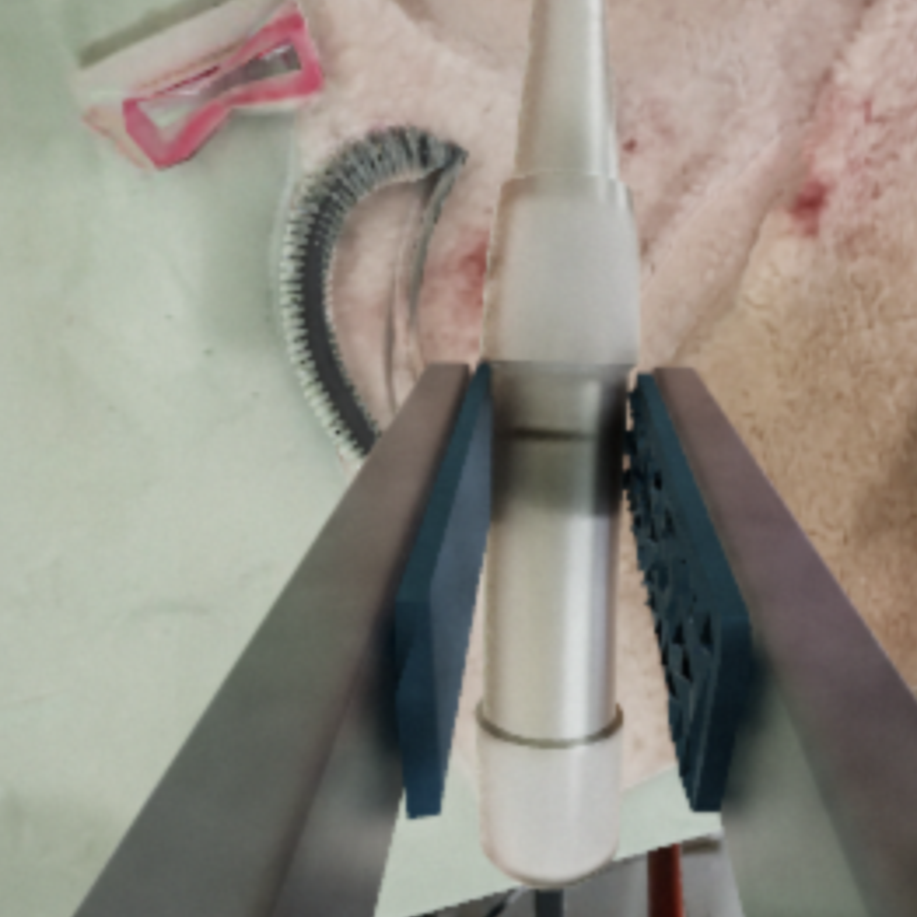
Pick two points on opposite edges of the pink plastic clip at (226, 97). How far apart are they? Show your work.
Real size ≈ 7.0 cm
Edge pixels: (140, 150), (314, 44)
Size in the image = √((314 − 140)² + (150 − 44)²) = 204 px
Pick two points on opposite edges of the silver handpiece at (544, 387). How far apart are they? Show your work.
Real size ≈ 1.8 cm
Edge pixels: (494, 387), (629, 389)
Size in the image = √((629 − 494)² + (389 − 387)²) = 135 px
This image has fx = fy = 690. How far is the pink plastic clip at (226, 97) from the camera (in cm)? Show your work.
Distance from the camera = focal length × real size / size in the image = 690 × 7.0 / 204 = 23.7 cm
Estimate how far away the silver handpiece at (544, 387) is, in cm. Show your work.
Distance from the camera = focal length × real size / size in the image = 690 × 1.8 / 135 = 9.2 cm
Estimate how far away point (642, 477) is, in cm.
8.1
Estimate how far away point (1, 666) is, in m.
0.260
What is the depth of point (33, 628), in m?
0.259
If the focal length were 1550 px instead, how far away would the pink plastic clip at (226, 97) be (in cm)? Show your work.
Distance from the camera = focal length × real size / size in the image = 1550 × 7.0 / 204 = 53.2 cm
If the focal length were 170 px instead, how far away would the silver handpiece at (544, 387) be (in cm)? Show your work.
Distance from the camera = focal length × real size / size in the image = 170 × 1.8 / 135 = 2.3 cm
